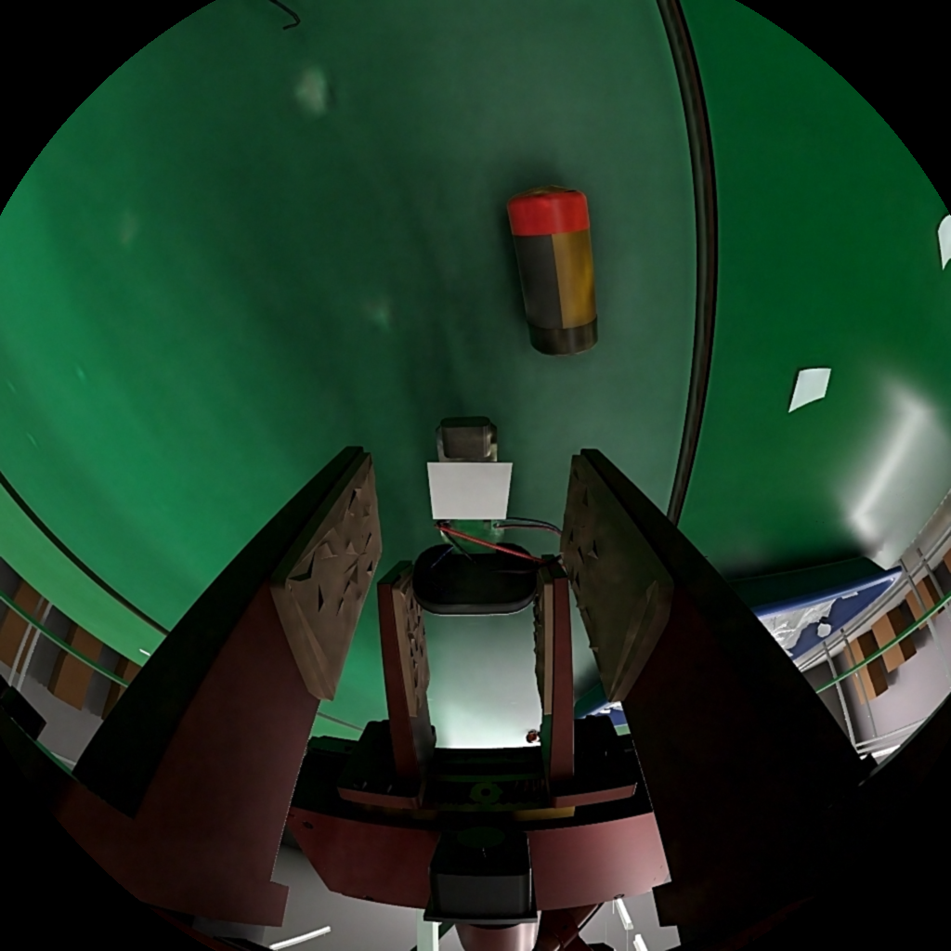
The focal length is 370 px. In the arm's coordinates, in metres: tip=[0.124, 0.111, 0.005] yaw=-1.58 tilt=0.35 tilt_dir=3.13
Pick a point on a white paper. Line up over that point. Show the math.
White paper: pixel (458, 496)
Spot straight below the gripper: (471, 484)
Gap right in the picture ≈ -0.002 m
Gap up in the picture ≈ -0.004 m
Picture right, in the arm's axes = (cos(yaw), sin(yaw)) = (cos(-1.58), sin(-1.58)) = (-0.009, -1.000)
Picture up, in the arm's axes = (-sin(yaw), cos(yaw)) = (1.000, -0.009)
Move = gap right × picture right + gap up × picture up = -0.002 × (-0.009, -1.000) + (-0.004) × (1.000, -0.009) = (-0.004, 0.002) m
New position = tip + move = (0.124, 0.111) + (-0.004, 0.002) = (0.120, 0.113) m
Length of the move = √((-0.004)² + 0.002²) = 0.004 m
Lined up before the move (within 0.02 m)? 0.004 < 0.02, so yes
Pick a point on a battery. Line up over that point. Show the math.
Battery: pixel (558, 324)
Spot straight below the gripper: (471, 484)
Gap right in the picture ≈ 0.018 m
Gap up in the picture ≈ 0.028 m
Picture right, in the arm's axes = (cos(yaw), sin(yaw)) = (cos(-1.58), sin(-1.58)) = (-0.009, -1.000)
Picture up, in the arm's axes = (-sin(yaw), cos(yaw)) = (1.000, -0.009)
Move = gap right × picture right + gap up × picture up = 0.018 × (-0.009, -1.000) + 0.028 × (1.000, -0.009) = (0.028, -0.018) m
New position = tip + move = (0.124, 0.111) + (0.028, -0.018) = (0.152, 0.093) m
Length of the move = √(0.028² + (-0.018)²) = 0.033 m
Lined up before the move (within 0.02 m)? 0.033 ≥ 0.02, so no
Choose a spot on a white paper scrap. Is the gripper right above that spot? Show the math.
White paper scrap: pixel (814, 386)
Spot straight below the gripper: (471, 484)
Gap right in the picture ≈ 0.119 m
Gap up in the picture ≈ 0.018 m
Picture right, in the arm's axes = (cos(yaw), sin(yaw)) = (cos(-1.58), sin(-1.58)) = (-0.009, -1.000)
Picture up, in the arm's axes = (-sin(yaw), cos(yaw)) = (1.000, -0.009)
Move = gap right × picture right + gap up × picture up = 0.119 × (-0.009, -1.000) + 0.018 × (1.000, -0.009) = (0.017, -0.119) m
New position = tip + move = (0.124, 0.111) + (0.017, -0.119) = (0.141, -0.008) m
Length of the move = √(0.017² + (-0.119)²) = 0.120 m
Lined up (within 0.02 m)? 0.120 ≥ 0.02, so no
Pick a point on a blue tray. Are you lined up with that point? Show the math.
Blue tray: pixel (759, 594)
Spot straight below the gripper: (471, 484)
Gap right in the picture ≈ 0.163 m
Gap up in the picture ≈ -0.101 m
Picture right, in the arm's axes = (cos(yaw), sin(yaw)) = (cos(-1.58), sin(-1.58)) = (-0.009, -1.000)
Picture up, in the arm's axes = (-sin(yaw), cos(yaw)) = (1.000, -0.009)
Move = gap right × picture right + gap up × picture up = 0.163 × (-0.009, -1.000) + (-0.101) × (1.000, -0.009) = (-0.102, -0.162) m
New position = tip + move = (0.124, 0.111) + (-0.102, -0.162) = (0.022, -0.051) m
Length of the move = √((-0.102)² + (-0.162)²) = 0.191 m
Lined up (within 0.02 m)? 0.191 ≥ 0.02, so no
